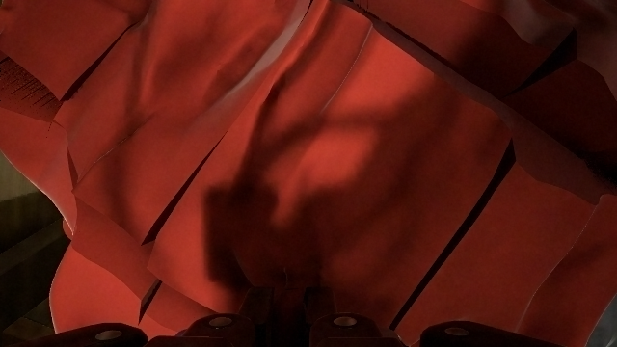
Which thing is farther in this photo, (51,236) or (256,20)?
(51,236)

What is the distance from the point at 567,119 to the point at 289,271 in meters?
0.097

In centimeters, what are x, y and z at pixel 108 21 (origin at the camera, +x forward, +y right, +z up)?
(19.8, -7.1, 5.4)

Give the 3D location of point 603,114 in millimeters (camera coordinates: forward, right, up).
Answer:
(155, 83, 17)

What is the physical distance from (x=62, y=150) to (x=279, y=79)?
0.290 ft

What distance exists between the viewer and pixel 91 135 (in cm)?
18.2

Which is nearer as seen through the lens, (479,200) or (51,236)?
(479,200)

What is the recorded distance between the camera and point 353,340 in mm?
74

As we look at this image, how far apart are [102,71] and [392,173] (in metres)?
0.116

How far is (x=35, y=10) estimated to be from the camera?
0.188 m

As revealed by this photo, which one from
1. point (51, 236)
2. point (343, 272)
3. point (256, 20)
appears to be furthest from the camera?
point (51, 236)

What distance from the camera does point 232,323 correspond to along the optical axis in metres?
0.097

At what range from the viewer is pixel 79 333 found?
0.094m

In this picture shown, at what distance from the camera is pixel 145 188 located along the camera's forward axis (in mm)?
162

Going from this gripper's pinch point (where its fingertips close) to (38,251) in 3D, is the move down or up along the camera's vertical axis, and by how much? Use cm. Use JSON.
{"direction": "down", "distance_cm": 2.6}

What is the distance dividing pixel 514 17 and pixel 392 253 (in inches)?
2.72

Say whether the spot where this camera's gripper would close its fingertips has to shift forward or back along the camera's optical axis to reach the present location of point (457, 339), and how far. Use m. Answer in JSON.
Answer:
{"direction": "back", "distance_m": 0.054}

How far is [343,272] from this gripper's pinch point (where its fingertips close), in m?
0.020

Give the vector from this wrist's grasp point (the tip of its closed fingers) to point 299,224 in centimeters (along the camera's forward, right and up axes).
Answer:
(0.9, 0.2, 2.6)

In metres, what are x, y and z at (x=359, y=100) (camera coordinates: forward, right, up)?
(0.160, 0.015, 0.021)

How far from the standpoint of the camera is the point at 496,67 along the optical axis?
167 mm

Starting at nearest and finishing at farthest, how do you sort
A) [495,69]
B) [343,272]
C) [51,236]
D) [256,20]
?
[343,272] → [495,69] → [256,20] → [51,236]

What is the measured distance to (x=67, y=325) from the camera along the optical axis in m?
0.186

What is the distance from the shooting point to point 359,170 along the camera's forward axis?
15.5 cm

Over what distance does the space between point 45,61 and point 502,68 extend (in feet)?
0.488
